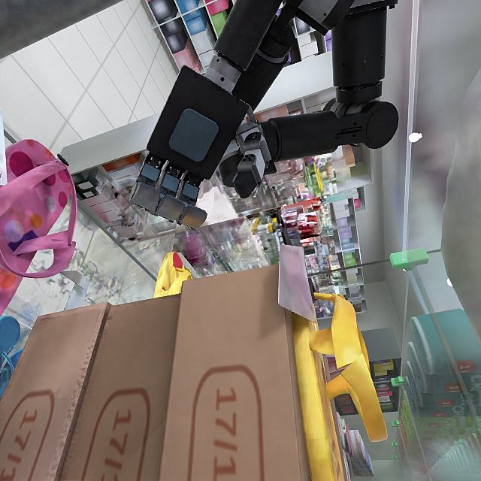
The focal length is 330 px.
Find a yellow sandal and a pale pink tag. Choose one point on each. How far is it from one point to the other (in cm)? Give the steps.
Yellow sandal: pixel (340, 335), depth ≈ 16.9 cm
Pale pink tag: pixel (294, 269), depth ≈ 18.8 cm
Gap across the image ≈ 3.9 cm
Depth gap = 18.8 - 16.9 = 1.9 cm
Straight-line distance = √(gap across the image² + depth gap²) = √(3.9² + 1.9²) = 4.3 cm
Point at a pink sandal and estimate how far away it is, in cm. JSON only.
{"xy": [25, 218], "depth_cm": 23.8}
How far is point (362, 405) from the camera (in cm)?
15.6
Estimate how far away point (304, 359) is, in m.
0.173
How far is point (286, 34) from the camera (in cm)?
46.1
